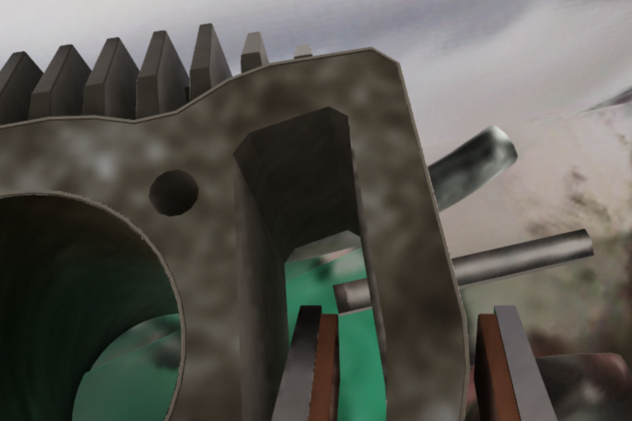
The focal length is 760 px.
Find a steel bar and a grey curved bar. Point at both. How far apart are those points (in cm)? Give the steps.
Steel bar: pixel (562, 252), depth ≈ 21.8 cm
Grey curved bar: pixel (461, 176), depth ≈ 22.3 cm
Difference in the image plane ≈ 3.6 cm
Depth difference = 22.3 - 21.8 = 0.5 cm
Straight-line distance = sqrt(difference in the image plane^2 + depth difference^2) = sqrt(3.6^2 + 0.5^2) = 3.6 cm
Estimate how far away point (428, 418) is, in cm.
11.4
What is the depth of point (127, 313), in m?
0.207
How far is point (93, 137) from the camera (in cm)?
13.1
